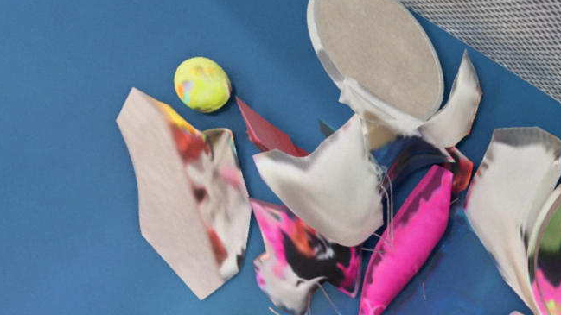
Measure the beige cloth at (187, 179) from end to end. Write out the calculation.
True span ≈ 21.9 cm
Opposite edges: (171, 107), (212, 292)
Span in the image = √((212 − 171)² + (292 − 107)²) = 189 px
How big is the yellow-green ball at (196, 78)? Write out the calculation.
True span ≈ 6.9 cm
Opposite edges: (181, 63), (222, 105)
Span in the image = √((222 − 181)² + (105 − 63)²) = 59 px
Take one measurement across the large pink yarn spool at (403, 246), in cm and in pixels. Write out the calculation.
True span ≈ 5.7 cm
Opposite edges: (383, 233), (425, 260)
Span in the image = √((425 − 383)² + (260 − 233)²) = 50 px
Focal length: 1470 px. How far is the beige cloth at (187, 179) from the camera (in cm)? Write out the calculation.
Distance from the camera = focal length × true span / span in the image = 1470 × 21.9 / 189 = 170.3 cm
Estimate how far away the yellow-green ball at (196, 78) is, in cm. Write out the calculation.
Distance from the camera = focal length × true span / span in the image = 1470 × 6.9 / 59 = 171.9 cm
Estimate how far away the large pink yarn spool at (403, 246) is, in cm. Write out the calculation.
Distance from the camera = focal length × true span / span in the image = 1470 × 5.7 / 50 = 167.6 cm
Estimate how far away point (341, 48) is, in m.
1.613
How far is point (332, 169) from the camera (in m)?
1.596
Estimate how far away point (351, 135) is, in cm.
159.9
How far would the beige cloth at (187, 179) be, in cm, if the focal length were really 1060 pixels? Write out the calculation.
Distance from the camera = focal length × true span / span in the image = 1060 × 21.9 / 189 = 122.8 cm
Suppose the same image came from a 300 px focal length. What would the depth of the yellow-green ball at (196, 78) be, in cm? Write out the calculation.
Distance from the camera = focal length × true span / span in the image = 300 × 6.9 / 59 = 35.1 cm
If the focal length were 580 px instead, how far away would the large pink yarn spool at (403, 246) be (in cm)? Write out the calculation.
Distance from the camera = focal length × true span / span in the image = 580 × 5.7 / 50 = 66.1 cm
